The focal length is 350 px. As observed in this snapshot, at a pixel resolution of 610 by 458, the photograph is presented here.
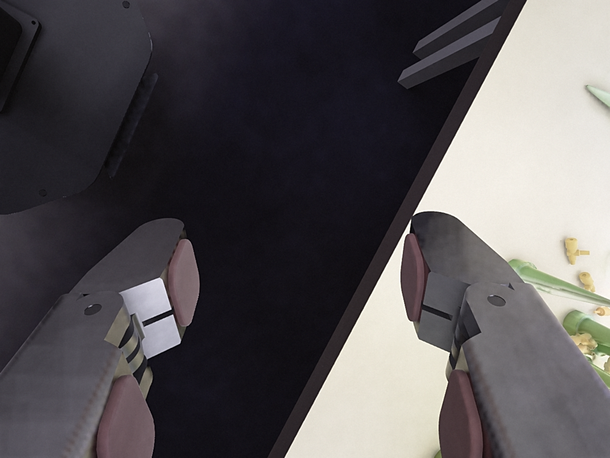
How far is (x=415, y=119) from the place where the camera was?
1.104 m

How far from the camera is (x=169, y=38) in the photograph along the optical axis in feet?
2.931

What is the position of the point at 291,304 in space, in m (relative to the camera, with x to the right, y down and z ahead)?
(-0.041, 0.234, 1.083)

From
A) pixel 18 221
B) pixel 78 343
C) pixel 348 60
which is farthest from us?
pixel 348 60

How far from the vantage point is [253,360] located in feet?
3.529

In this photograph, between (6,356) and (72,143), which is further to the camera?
(6,356)

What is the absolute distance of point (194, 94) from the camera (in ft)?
3.041

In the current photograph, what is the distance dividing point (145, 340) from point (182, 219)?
88.3 cm

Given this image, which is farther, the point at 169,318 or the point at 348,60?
the point at 348,60

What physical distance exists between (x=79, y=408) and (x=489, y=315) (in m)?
0.106

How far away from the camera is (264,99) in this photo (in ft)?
3.202

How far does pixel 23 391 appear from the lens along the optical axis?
8.3cm

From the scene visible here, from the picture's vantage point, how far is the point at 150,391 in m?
1.007

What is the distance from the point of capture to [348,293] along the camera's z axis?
3.703 feet

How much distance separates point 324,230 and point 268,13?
2.042 feet

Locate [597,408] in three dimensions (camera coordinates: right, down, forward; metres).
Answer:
(0.062, 0.038, 0.074)

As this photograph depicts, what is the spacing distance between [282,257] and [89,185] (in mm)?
545

